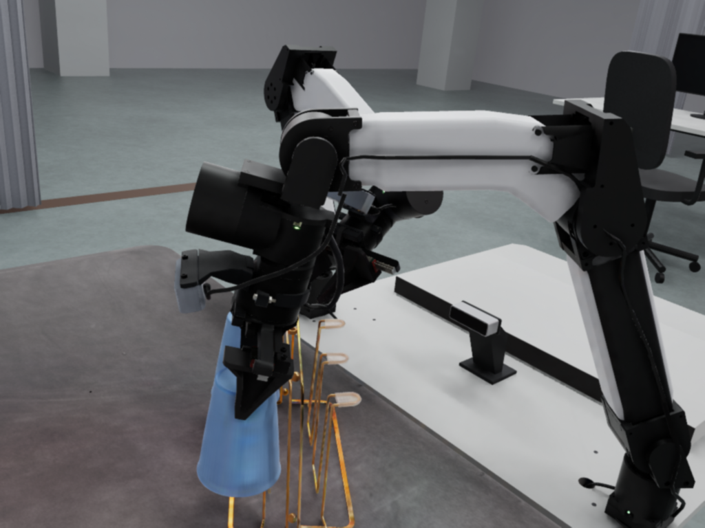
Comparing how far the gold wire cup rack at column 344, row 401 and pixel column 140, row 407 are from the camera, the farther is pixel column 140, row 407.
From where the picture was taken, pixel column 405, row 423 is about 0.863 m away.
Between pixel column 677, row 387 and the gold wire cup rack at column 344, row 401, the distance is 0.564 m.
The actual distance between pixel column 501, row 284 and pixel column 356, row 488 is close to 0.610 m.
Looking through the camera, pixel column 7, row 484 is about 0.700 m away.
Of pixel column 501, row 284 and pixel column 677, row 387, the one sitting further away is pixel column 501, row 284.
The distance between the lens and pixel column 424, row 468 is 0.785 m.
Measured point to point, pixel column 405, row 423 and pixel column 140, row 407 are 0.340 m apart.
